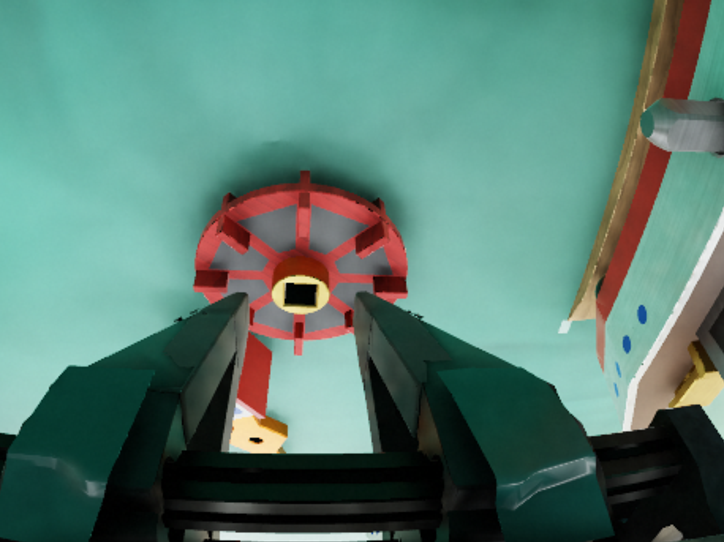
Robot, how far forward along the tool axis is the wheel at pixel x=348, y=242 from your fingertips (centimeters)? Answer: 0.8
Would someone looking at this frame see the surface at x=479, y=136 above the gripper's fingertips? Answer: yes
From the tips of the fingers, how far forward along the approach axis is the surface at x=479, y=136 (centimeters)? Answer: 1.2
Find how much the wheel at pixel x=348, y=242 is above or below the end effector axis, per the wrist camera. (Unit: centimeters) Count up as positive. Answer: 1.4
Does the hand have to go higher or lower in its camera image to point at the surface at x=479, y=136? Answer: up
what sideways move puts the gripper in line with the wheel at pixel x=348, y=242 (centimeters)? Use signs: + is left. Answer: -1.4
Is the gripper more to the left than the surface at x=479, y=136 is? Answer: yes
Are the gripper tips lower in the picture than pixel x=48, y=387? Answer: no
